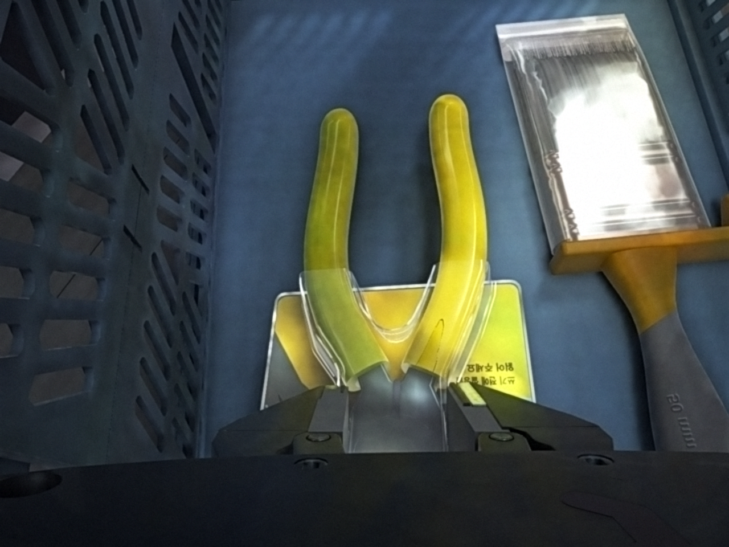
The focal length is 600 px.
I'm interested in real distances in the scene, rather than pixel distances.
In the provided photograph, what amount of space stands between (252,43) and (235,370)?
13.3 centimetres

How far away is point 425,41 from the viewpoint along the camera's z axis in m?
0.238

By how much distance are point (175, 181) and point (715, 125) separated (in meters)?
0.186

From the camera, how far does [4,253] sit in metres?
0.082

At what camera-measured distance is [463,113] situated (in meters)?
0.190

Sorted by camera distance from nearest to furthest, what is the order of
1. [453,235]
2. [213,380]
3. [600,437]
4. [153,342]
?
[600,437]
[153,342]
[453,235]
[213,380]

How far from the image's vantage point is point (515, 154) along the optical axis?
21.7 centimetres

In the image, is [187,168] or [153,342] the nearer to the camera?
[153,342]

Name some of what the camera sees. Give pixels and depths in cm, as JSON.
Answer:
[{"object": "paintbrush", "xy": [570, 73], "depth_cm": 21.4}]

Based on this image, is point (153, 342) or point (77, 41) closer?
point (77, 41)

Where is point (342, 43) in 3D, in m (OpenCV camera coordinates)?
(-0.009, -0.091, 0.239)

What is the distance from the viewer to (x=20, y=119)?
233mm

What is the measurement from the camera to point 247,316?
0.638 feet

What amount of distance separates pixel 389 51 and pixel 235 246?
10.0 centimetres

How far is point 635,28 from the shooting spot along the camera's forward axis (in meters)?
0.239

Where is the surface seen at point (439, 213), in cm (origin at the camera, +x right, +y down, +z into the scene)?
(2.6, -2.1, 20.8)

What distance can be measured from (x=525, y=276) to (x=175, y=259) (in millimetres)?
110

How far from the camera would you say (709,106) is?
219 mm
